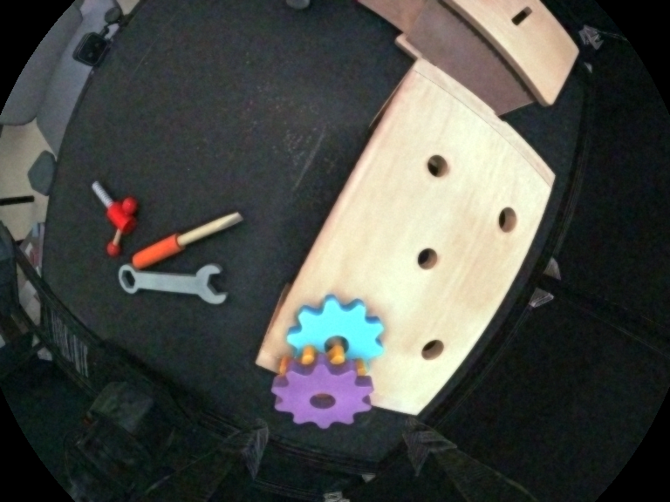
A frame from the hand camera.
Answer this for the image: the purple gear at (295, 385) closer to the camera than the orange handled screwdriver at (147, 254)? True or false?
true
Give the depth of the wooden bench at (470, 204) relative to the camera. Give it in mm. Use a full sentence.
From the lens, the wooden bench at (470, 204) is about 124 mm away.
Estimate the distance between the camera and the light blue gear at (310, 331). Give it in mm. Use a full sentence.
The z-distance from the camera to the light blue gear at (310, 331) is 122 mm.
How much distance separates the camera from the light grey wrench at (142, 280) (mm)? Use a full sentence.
As far as I can tell, the light grey wrench at (142, 280) is 238 mm from the camera.
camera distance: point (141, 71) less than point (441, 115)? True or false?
false
